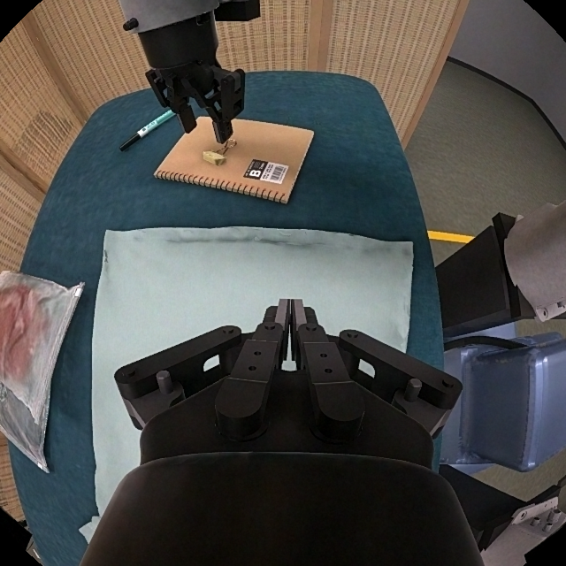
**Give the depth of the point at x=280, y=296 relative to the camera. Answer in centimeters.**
26.9

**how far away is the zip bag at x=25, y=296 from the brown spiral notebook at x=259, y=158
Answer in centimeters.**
41.0

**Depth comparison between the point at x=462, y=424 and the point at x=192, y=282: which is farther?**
point at x=462, y=424

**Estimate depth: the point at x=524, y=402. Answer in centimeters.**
22.5

